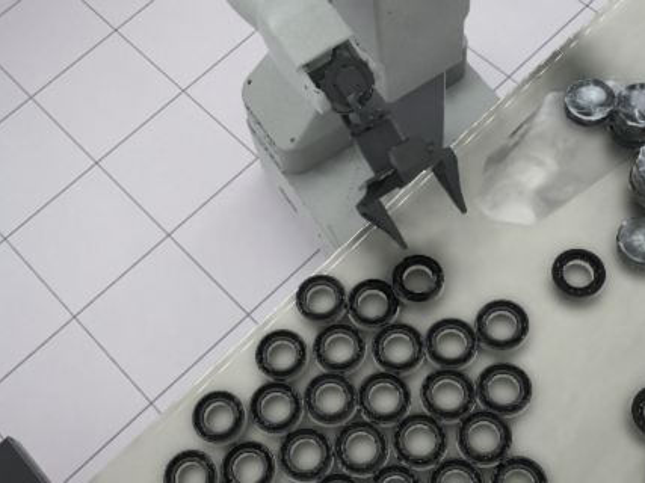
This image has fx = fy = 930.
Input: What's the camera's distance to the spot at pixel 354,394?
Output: 126 cm.
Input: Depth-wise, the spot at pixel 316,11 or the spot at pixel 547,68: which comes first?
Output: The spot at pixel 316,11.
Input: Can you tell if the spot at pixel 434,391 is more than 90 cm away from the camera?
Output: Yes.
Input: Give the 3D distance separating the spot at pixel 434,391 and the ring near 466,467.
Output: 11 cm.
